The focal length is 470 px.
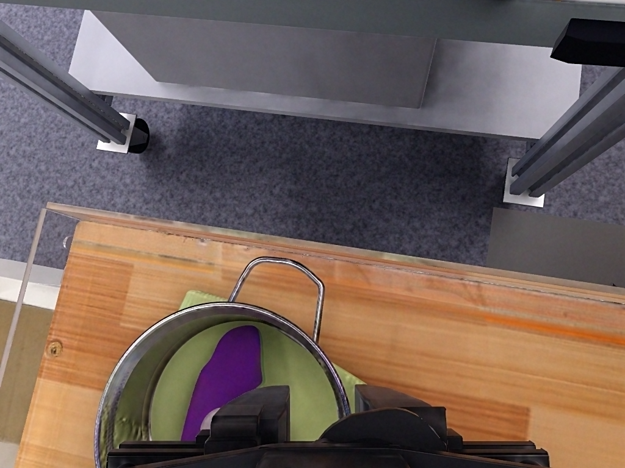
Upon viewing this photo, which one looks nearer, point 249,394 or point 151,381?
point 249,394

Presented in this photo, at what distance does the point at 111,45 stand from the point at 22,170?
13.27 inches

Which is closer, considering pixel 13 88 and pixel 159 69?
pixel 159 69

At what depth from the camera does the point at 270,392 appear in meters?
0.139

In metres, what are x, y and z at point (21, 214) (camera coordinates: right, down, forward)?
(-0.498, -0.034, 0.804)

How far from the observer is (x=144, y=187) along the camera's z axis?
0.784 meters

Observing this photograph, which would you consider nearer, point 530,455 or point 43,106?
point 530,455

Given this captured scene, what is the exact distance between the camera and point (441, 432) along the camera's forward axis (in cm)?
10.5

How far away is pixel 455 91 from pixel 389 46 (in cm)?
15.4

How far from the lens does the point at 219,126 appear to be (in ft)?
2.575

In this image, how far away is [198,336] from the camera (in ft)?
0.664

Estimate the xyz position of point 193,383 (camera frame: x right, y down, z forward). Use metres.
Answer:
(-0.050, 0.063, 0.199)

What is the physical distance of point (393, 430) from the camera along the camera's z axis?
9.9cm

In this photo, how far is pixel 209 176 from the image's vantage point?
0.772 meters

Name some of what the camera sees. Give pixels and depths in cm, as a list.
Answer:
- silver metal container [135, 382]: 18.6 cm

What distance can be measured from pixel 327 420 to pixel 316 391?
0.012m

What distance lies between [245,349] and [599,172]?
693 mm

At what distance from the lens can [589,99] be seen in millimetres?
403
